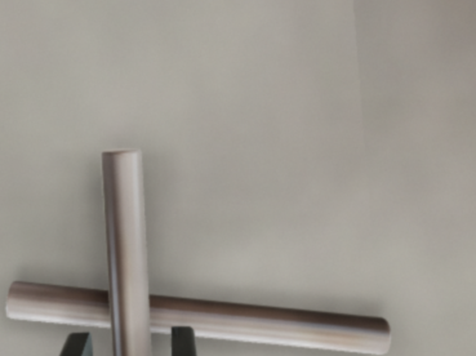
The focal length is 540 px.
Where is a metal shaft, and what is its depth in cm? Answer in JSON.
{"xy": [124, 219], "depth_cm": 15.8}
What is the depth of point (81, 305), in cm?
17.4
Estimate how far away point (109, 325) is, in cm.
17.6
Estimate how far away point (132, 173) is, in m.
0.16
